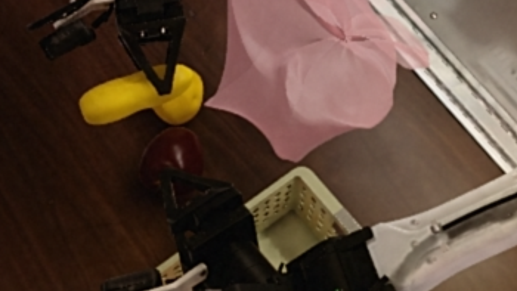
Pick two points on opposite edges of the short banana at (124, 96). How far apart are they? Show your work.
Real span ~ 11.7 cm
Edge pixels: (81, 112), (191, 73)
Apparent span = sqrt((191 - 81)**2 + (112 - 73)**2) = 117 px
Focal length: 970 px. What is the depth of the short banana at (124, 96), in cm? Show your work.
Distance = focal length * real span / apparent span = 970 * 11.7 / 117 = 97.0 cm
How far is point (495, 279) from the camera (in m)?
1.133
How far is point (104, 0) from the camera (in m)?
0.976
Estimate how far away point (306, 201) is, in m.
1.097
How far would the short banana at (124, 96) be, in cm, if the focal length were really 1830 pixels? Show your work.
Distance = focal length * real span / apparent span = 1830 * 11.7 / 117 = 183.0 cm
